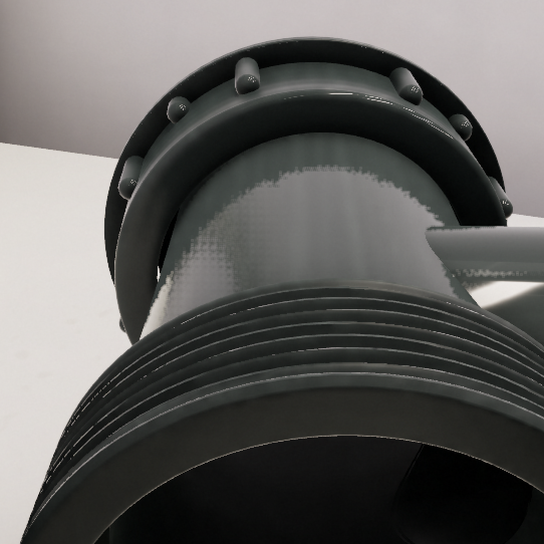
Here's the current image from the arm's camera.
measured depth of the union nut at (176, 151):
136 mm
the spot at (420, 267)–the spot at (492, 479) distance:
47 mm
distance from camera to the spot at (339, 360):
67 mm
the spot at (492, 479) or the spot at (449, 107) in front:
the spot at (492, 479)
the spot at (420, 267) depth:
96 mm
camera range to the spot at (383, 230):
103 mm
